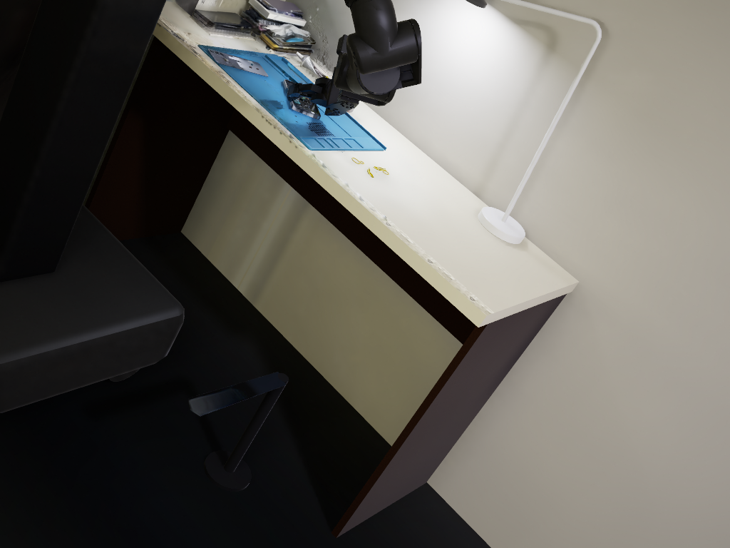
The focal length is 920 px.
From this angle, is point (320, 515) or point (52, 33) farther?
point (320, 515)

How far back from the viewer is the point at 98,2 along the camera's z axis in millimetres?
1656

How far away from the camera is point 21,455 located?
196.4 centimetres

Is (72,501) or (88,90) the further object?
(72,501)

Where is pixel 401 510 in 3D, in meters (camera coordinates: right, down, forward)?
(0.095, 0.621, 2.421)

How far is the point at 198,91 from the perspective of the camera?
2.586 meters

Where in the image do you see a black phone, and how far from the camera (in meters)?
(237, 21), 2.453 meters

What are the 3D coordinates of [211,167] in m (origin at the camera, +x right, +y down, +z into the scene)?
(-0.478, -0.332, 2.870)

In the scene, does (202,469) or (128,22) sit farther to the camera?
(202,469)

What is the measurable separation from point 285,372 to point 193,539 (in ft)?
2.395

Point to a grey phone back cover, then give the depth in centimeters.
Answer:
(243, 64), 229.1 centimeters

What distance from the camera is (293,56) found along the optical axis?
2547 mm

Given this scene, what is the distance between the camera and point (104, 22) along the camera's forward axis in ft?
5.543

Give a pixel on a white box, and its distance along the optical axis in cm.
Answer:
(271, 17), 248.3 cm

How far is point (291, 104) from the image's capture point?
2224 millimetres

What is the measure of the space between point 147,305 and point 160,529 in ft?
1.662

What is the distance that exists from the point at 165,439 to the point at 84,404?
207 millimetres

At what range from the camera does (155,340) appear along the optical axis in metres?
2.163

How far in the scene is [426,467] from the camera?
2.429 metres

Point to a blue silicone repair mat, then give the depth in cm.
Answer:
(276, 101), 220.9 cm

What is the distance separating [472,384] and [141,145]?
3.742 ft
